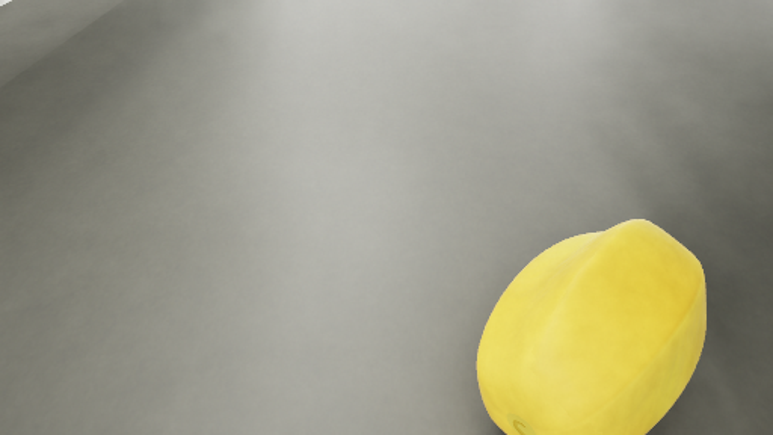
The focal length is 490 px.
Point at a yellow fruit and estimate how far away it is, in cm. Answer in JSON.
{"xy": [625, 331], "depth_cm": 12.0}
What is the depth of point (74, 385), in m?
0.168
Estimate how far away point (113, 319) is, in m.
0.189
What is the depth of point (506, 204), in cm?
23.1
